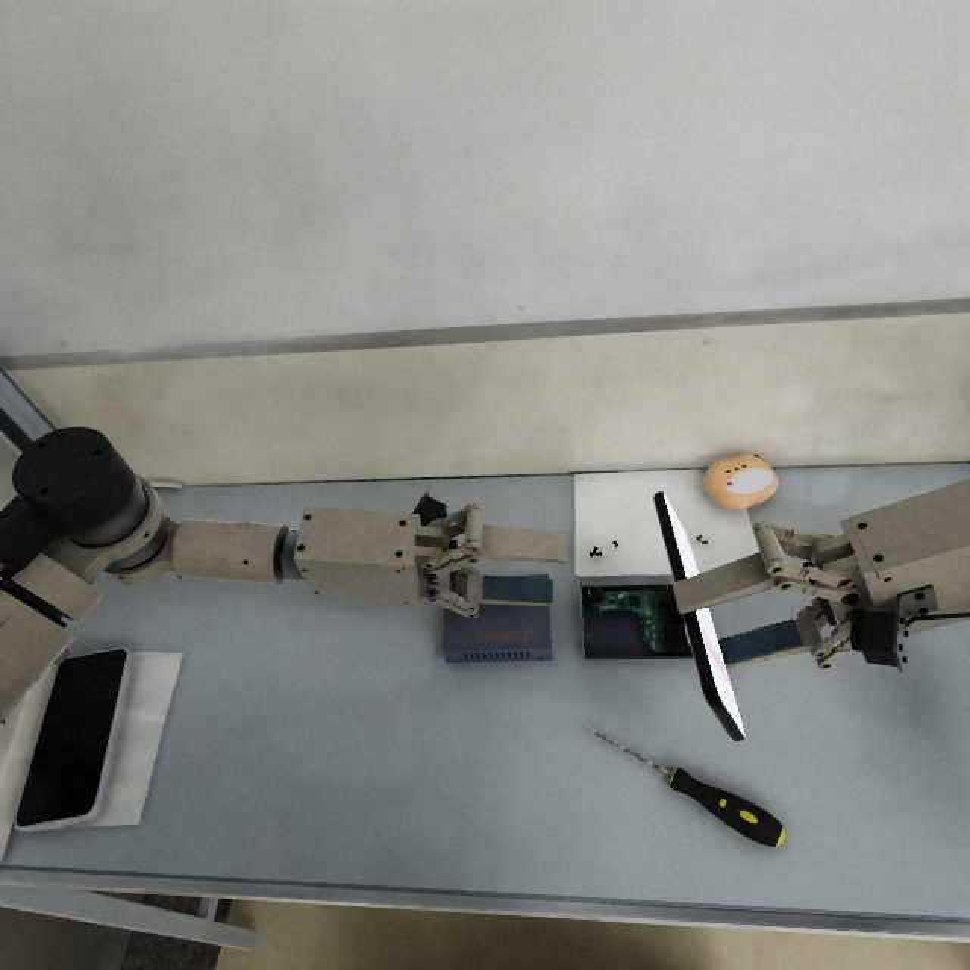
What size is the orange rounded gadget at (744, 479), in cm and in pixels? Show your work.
True span ≈ 6.7 cm
Edges: (708, 492), (772, 471)
Span in the image = √((772 − 708)² + (492 − 471)²) = 67 px
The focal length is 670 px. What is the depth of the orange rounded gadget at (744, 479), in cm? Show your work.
Distance = focal length × true span / span in the image = 670 × 6.7 / 67 = 67.0 cm
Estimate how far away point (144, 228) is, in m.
0.530
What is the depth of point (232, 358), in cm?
62.0
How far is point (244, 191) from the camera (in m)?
0.502
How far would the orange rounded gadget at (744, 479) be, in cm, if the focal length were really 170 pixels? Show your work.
Distance = focal length × true span / span in the image = 170 × 6.7 / 67 = 17.0 cm
